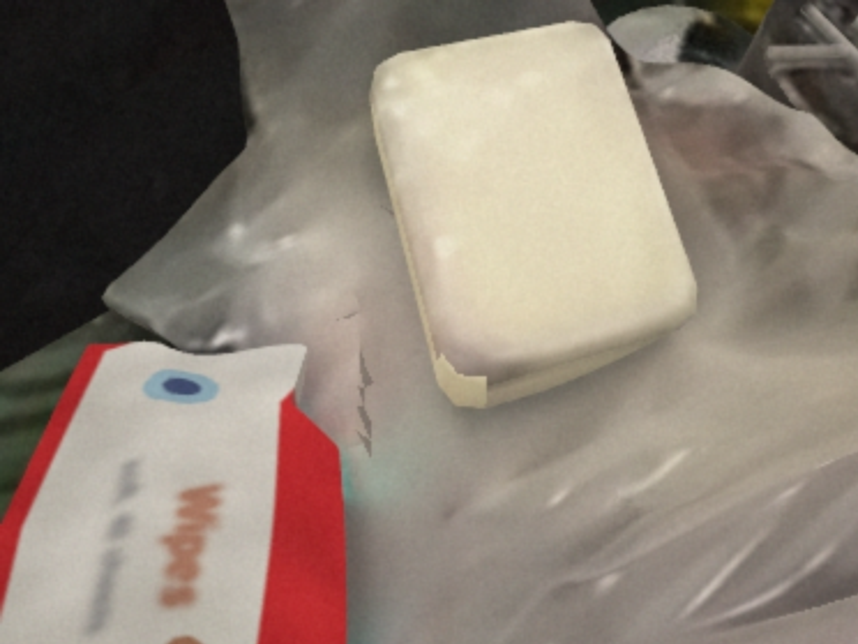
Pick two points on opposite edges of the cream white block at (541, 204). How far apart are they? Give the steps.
True span ≈ 8.2 cm
Edge pixels: (401, 241), (657, 175)
Apparent span = √((657 - 401)² + (241 - 175)²) = 264 px
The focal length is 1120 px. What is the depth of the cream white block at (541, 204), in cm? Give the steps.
Distance from the camera = focal length · true span / apparent span = 1120 · 8.2 / 264 = 34.8 cm
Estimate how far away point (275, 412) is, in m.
0.335
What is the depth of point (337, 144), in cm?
39.2
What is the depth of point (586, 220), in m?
0.343
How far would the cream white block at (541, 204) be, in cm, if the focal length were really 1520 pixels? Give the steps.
Distance from the camera = focal length · true span / apparent span = 1520 · 8.2 / 264 = 47.2 cm
